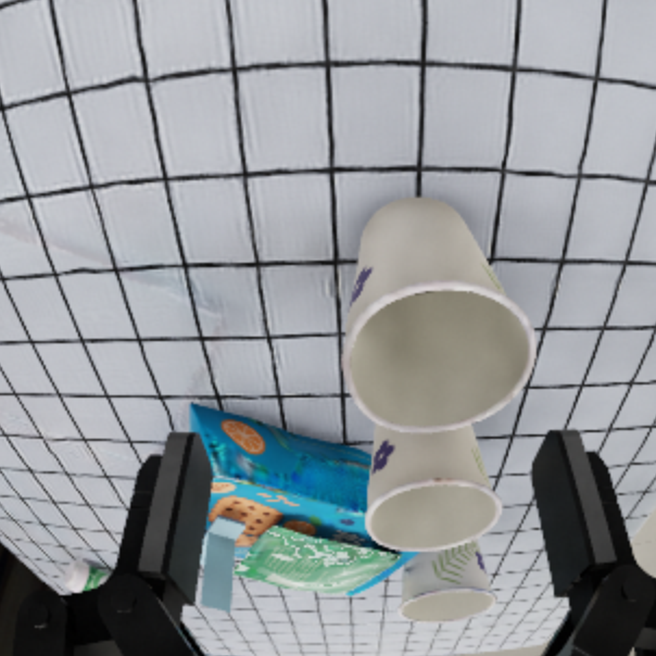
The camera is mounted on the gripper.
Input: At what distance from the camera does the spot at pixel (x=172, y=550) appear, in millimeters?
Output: 98 mm.
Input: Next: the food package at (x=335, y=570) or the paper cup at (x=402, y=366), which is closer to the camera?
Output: The paper cup.
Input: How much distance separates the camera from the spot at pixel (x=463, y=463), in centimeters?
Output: 24.3 cm.
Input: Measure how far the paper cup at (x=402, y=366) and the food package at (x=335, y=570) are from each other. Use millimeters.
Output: 193 mm.
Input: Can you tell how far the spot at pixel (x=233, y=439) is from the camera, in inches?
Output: 11.8 in.
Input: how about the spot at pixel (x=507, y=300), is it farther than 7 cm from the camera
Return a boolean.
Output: True
